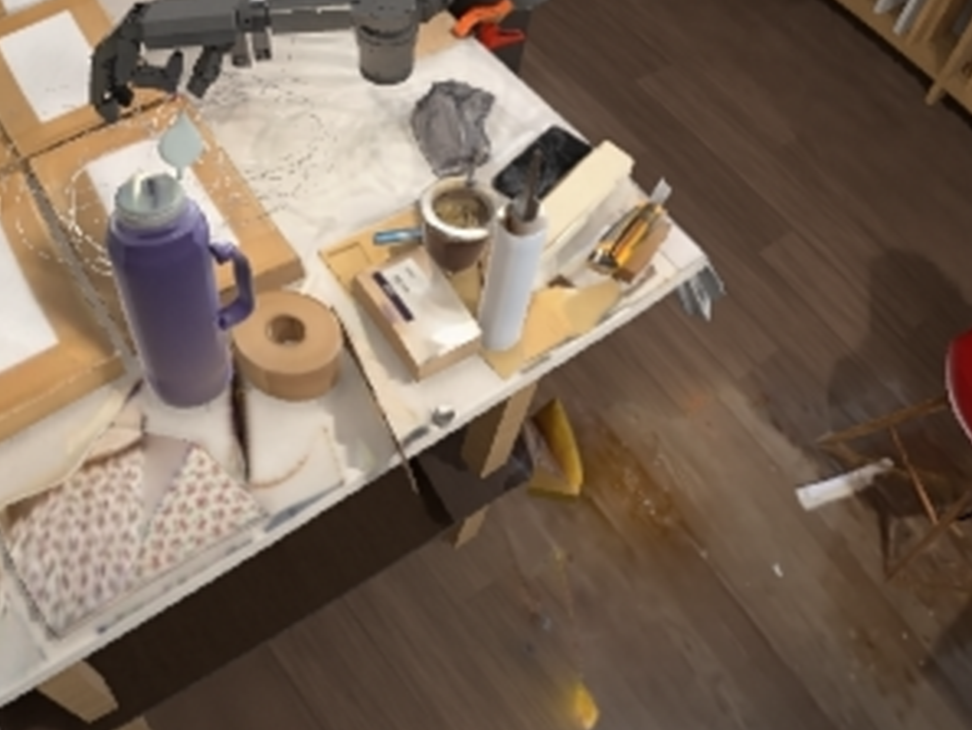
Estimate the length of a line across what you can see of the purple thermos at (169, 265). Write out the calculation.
Physical size ≈ 11.8 cm
Edge pixels: (114, 283), (234, 245)
Size in pixels = sqrt((234 - 114)^2 + (283 - 245)^2) = 126 px
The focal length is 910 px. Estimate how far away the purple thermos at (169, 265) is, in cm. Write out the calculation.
Distance = focal length * physical size / size in pixels = 910 * 11.8 / 126 = 85.2 cm
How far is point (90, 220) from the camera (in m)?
1.097
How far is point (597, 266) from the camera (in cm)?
110.7
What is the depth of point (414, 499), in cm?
167.6
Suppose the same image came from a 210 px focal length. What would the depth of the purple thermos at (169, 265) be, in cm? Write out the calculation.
Distance = focal length * physical size / size in pixels = 210 * 11.8 / 126 = 19.7 cm
